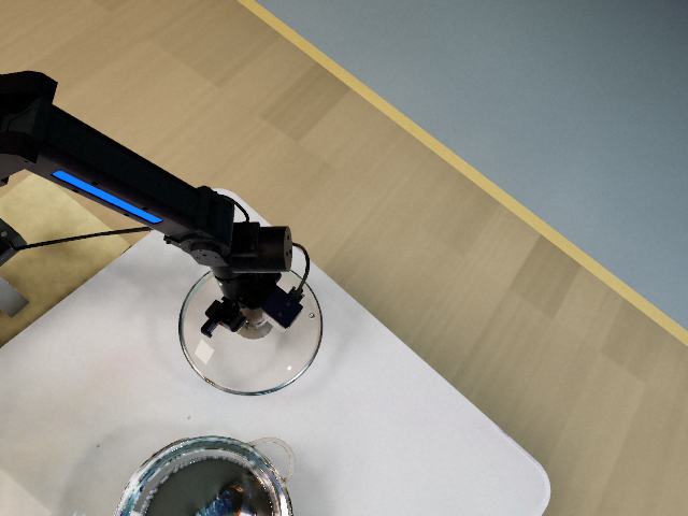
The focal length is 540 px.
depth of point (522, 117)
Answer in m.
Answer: About 2.34 m.
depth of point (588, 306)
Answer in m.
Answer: About 2.00 m.
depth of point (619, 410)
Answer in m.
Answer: About 1.84 m.
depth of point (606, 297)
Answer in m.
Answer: About 2.03 m.
